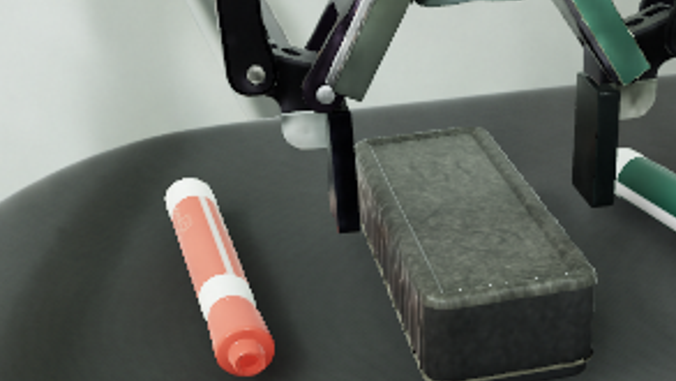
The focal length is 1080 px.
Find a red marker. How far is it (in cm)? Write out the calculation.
Pixel: (204, 243)
Opposite edges: (184, 254), (230, 238)
Size in the image = √((230 − 184)² + (254 − 238)²) = 49 px
True size ≈ 1.6 cm
Distance from the camera = focal length × true size / size in the image = 1080 × 1.6 / 49 = 35.3 cm
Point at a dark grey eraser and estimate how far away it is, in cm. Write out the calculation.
Pixel: (464, 222)
Opposite edges: (387, 290), (558, 222)
Size in the image = √((558 − 387)² + (290 − 222)²) = 184 px
True size ≈ 5.7 cm
Distance from the camera = focal length × true size / size in the image = 1080 × 5.7 / 184 = 33.5 cm
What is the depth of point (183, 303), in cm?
36.2
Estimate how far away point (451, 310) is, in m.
0.287
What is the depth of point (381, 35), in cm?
28.5
